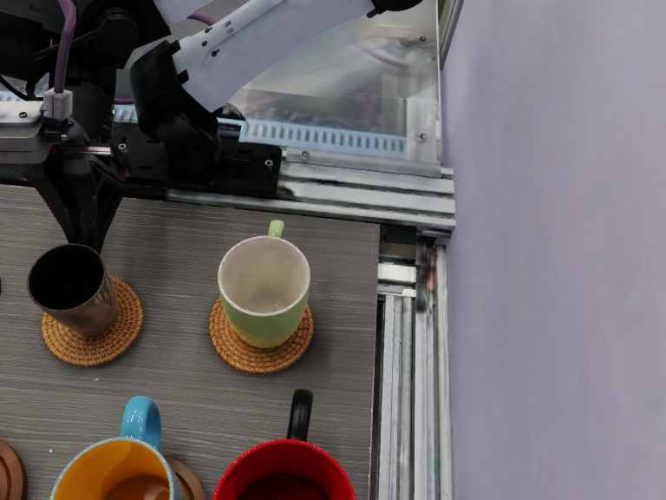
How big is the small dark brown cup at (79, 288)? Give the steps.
True size ≈ 9.5 cm
Edge pixels: (38, 257), (117, 317)
Apparent size = √((117 - 38)² + (317 - 257)²) = 99 px
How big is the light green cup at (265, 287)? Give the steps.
True size ≈ 9.9 cm
Edge pixels: (237, 243), (293, 332)
Apparent size = √((293 - 237)² + (332 - 243)²) = 105 px
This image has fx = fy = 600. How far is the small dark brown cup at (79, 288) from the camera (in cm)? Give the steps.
Depth = focal length · true size / apparent size = 600 · 9.5 / 99 = 57.6 cm
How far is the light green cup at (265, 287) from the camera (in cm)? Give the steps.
Depth = focal length · true size / apparent size = 600 · 9.9 / 105 = 56.6 cm
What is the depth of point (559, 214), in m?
0.418
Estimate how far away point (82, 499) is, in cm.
47.2
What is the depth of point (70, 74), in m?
0.530
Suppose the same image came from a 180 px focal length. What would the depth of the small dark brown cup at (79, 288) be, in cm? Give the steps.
Depth = focal length · true size / apparent size = 180 · 9.5 / 99 = 17.3 cm
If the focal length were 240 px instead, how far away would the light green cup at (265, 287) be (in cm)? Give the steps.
Depth = focal length · true size / apparent size = 240 · 9.9 / 105 = 22.6 cm
